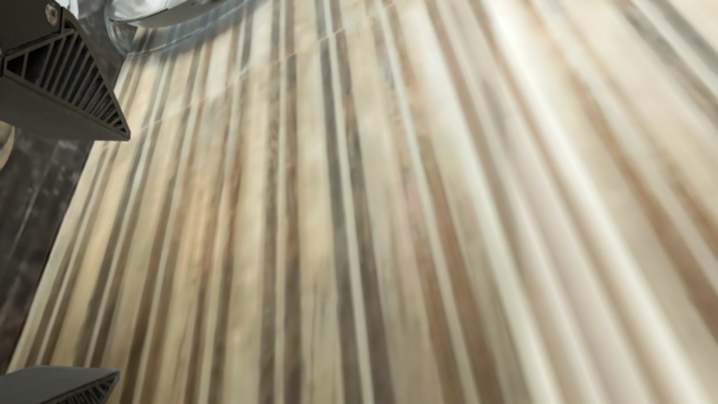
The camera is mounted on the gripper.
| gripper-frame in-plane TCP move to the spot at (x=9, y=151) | 21.5 cm left, then 8.8 cm up. |
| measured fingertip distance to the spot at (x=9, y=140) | 36.9 cm. |
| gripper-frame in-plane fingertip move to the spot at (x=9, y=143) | 21.7 cm left, then 9.5 cm up. |
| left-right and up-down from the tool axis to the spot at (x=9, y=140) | 21.7 cm left, then 9.8 cm up. |
